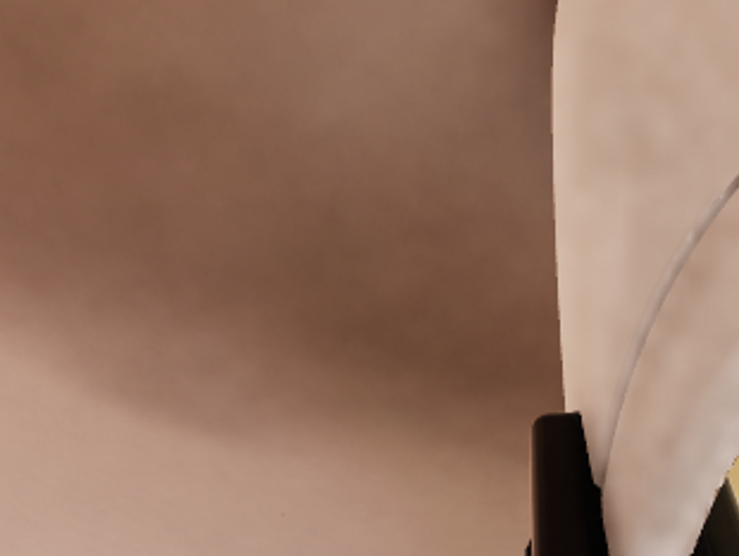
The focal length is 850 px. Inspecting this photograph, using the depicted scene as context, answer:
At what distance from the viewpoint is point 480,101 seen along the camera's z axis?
205 millimetres

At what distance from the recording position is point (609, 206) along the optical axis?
0.079 m

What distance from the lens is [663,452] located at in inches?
2.14

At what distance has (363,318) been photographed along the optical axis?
255 mm

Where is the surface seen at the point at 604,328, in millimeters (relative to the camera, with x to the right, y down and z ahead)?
(21, 5, 75)

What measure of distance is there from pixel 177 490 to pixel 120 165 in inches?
5.81

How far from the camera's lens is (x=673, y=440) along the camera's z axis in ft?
0.175

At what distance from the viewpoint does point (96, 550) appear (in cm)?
37.1

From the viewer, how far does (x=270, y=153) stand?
8.82 inches

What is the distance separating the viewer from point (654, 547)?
2.30 inches

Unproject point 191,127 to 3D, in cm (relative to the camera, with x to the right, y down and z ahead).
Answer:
(-4.8, -3.9, 22.3)

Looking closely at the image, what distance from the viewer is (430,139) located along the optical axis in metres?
0.214

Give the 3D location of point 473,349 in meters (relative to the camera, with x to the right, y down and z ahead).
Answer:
(0.031, 0.022, 0.257)
